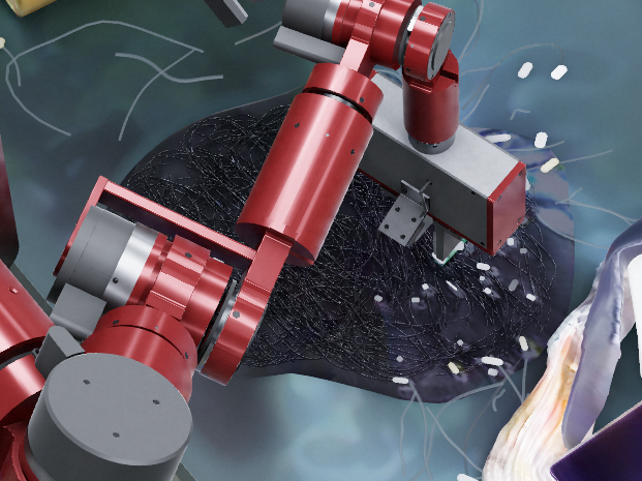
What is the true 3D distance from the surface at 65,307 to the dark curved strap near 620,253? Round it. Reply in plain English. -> Around 0.5 meters.
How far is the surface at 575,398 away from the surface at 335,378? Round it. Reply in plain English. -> roughly 0.2 meters
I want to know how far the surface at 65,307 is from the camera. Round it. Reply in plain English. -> Roughly 2.5 meters.
